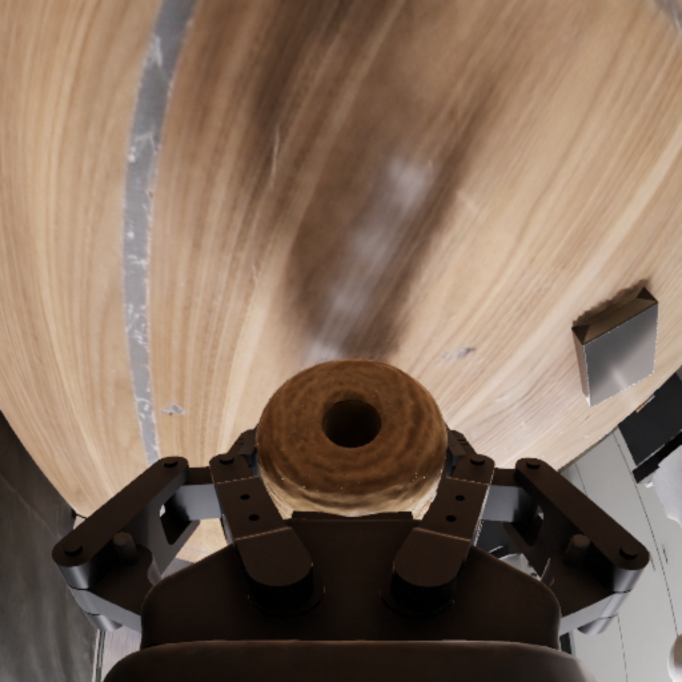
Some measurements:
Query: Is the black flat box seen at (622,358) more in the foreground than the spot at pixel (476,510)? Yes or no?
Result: No.
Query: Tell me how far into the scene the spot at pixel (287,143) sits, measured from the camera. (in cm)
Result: 13.6 cm.
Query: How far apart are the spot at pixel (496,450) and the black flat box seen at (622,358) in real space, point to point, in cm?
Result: 15.7 cm.
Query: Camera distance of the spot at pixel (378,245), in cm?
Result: 17.1 cm.
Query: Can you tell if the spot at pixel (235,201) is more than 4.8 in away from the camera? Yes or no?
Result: Yes.
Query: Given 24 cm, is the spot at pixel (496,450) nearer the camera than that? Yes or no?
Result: No.
